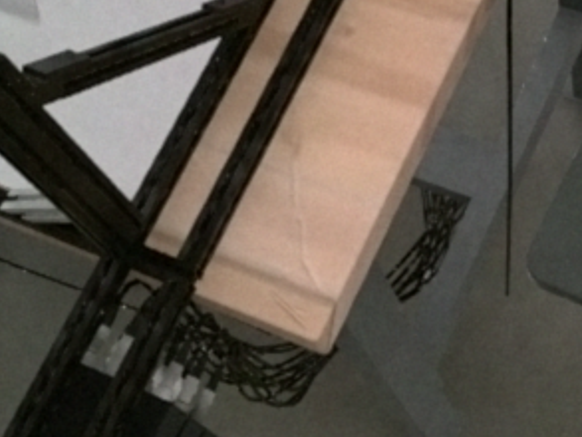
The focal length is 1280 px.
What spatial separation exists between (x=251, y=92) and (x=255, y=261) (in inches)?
6.07

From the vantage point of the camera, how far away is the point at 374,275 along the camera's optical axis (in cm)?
124.7

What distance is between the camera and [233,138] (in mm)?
1078

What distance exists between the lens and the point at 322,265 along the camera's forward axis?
1.012m

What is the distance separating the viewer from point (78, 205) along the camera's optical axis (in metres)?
0.953

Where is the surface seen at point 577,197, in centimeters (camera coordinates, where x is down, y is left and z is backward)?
(-1.5, -20.4, -89.7)

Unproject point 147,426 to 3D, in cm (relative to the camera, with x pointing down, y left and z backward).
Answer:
(16.0, 11.0, -99.7)

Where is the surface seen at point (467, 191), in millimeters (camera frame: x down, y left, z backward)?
(-34, -225, -1618)

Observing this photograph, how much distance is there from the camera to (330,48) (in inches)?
42.83

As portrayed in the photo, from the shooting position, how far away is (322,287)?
3.297ft

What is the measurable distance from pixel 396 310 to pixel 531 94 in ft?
1.442

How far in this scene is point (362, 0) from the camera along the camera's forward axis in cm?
109.8

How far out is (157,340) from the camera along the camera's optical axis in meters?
1.002

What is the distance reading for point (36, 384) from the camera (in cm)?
101.3

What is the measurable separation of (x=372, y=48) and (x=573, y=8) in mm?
681
